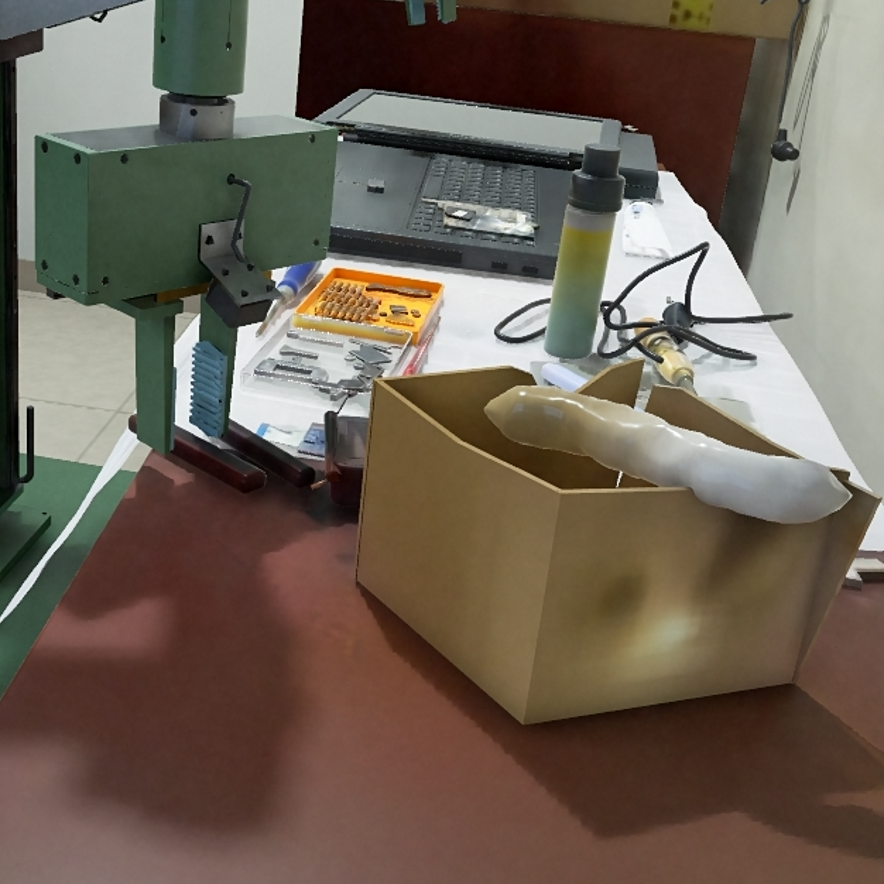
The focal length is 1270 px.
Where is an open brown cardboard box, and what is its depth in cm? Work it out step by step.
Location: (749, 527)
Endpoints: (355, 554), (871, 523)
Size in the image = sqrt((871 - 355)^2 + (554 - 523)^2) = 517 px
True size ≈ 21.2 cm
Distance from the camera = focal length * true size / size in the image = 1270 * 21.2 / 517 = 52.1 cm
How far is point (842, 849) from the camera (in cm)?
44.0
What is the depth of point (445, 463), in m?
0.506
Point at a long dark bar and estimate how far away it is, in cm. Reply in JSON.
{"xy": [216, 465], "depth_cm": 65.2}
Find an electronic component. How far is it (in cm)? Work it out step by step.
Location: (475, 219)
Endpoints: (443, 214), (539, 227)
Size in the image = sqrt((539 - 443)^2 + (227 - 214)^2) = 97 px
True size ≈ 8.4 cm
Distance from the camera = focal length * true size / size in the image = 1270 * 8.4 / 97 = 110.0 cm
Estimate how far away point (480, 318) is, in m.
0.942
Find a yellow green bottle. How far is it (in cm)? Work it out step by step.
Location: (566, 333)
Endpoints: (566, 360), (591, 212)
Size in the image = sqrt((591 - 566)^2 + (360 - 212)^2) = 150 px
True size ≈ 10.4 cm
Distance from the camera = focal length * true size / size in the image = 1270 * 10.4 / 150 = 88.1 cm
